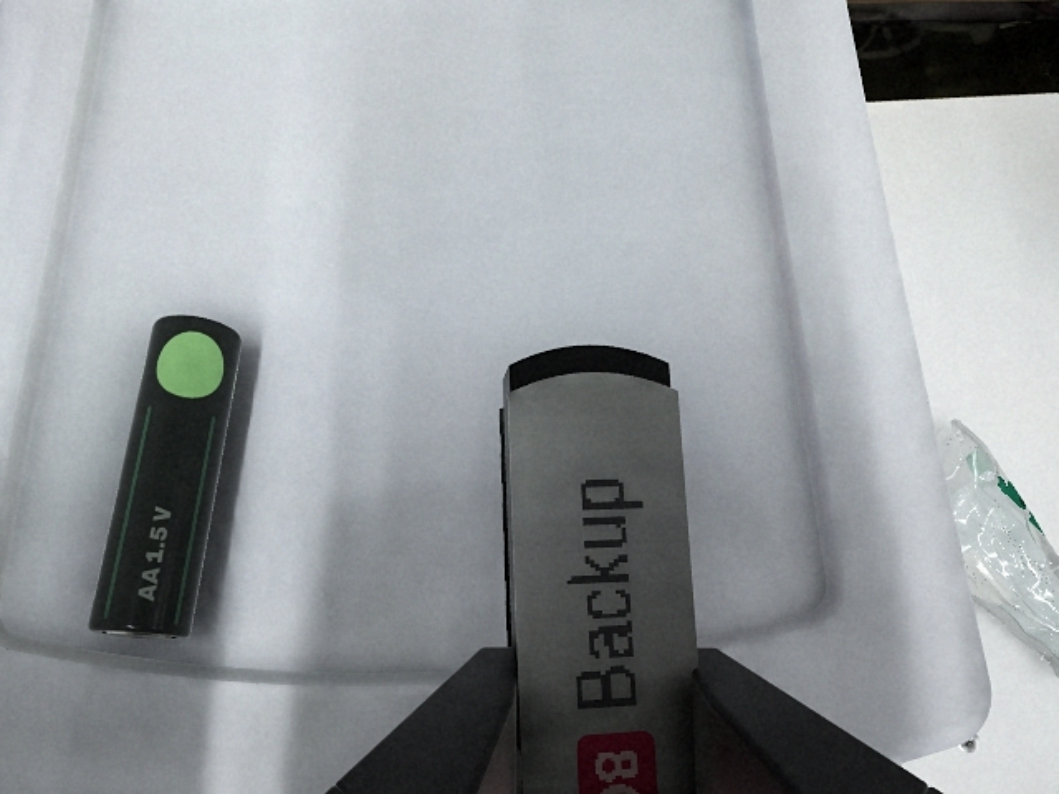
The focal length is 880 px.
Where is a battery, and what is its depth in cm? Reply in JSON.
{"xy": [179, 487], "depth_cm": 13.1}
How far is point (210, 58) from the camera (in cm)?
18.1
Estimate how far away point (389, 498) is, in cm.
14.8
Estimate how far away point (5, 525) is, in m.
0.14
